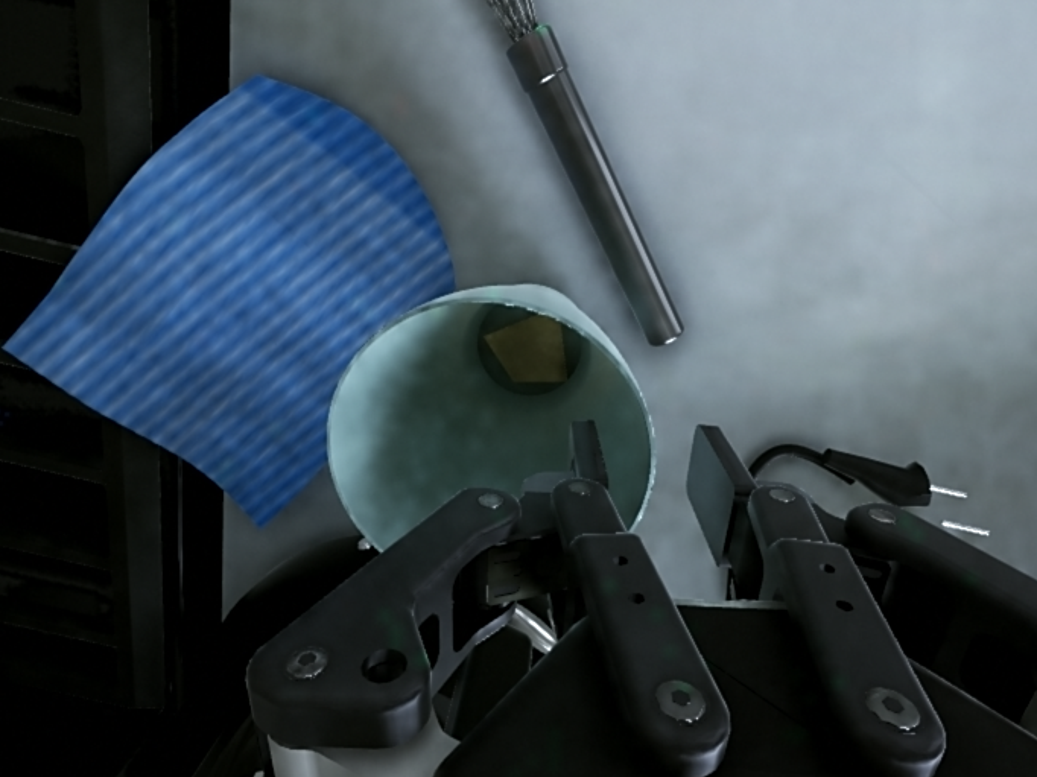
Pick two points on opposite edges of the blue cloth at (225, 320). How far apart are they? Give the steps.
Actual size ~ 16.9 cm
Endpoints: (141, 435), (370, 126)
Size in the image = sqrt((370 - 141)**2 + (435 - 126)**2) = 385 px
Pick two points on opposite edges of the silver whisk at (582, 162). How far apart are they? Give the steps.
Actual size ~ 1.7 cm
Endpoints: (564, 171), (605, 152)
Size in the image = sqrt((605 - 564)**2 + (171 - 152)**2) = 45 px
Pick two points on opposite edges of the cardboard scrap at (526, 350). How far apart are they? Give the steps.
Actual size ~ 3.1 cm
Endpoints: (494, 354), (562, 346)
Size in the image = sqrt((562 - 494)**2 + (354 - 346)**2) = 68 px
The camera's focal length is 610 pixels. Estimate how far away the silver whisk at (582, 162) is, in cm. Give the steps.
Distance = focal length * actual size / size in the image = 610 * 1.7 / 45 = 23.0 cm
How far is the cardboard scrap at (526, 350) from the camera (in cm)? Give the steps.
Distance = focal length * actual size / size in the image = 610 * 3.1 / 68 = 27.8 cm
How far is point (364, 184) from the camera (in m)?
0.251
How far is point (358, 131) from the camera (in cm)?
24.9
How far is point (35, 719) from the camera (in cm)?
35.9
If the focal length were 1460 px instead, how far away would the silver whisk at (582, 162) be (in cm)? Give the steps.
Distance = focal length * actual size / size in the image = 1460 * 1.7 / 45 = 55.2 cm
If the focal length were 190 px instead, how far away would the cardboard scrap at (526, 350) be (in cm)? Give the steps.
Distance = focal length * actual size / size in the image = 190 * 3.1 / 68 = 8.7 cm
